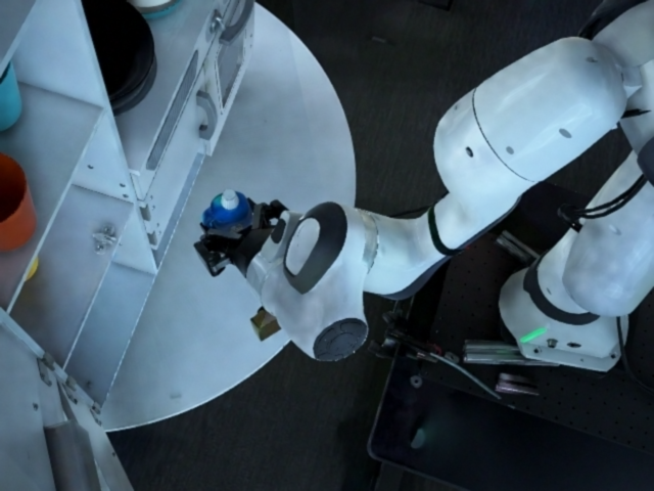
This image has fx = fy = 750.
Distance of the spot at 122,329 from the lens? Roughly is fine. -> 124 centimetres
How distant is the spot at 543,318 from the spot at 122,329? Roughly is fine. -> 68 centimetres
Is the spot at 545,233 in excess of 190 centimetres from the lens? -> no
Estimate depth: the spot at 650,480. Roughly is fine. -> 124 centimetres
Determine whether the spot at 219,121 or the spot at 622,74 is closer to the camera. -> the spot at 622,74
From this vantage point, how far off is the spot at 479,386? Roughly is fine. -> 126 centimetres
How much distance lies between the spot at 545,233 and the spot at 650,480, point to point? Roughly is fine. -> 46 centimetres
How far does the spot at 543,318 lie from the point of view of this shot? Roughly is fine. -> 118 centimetres
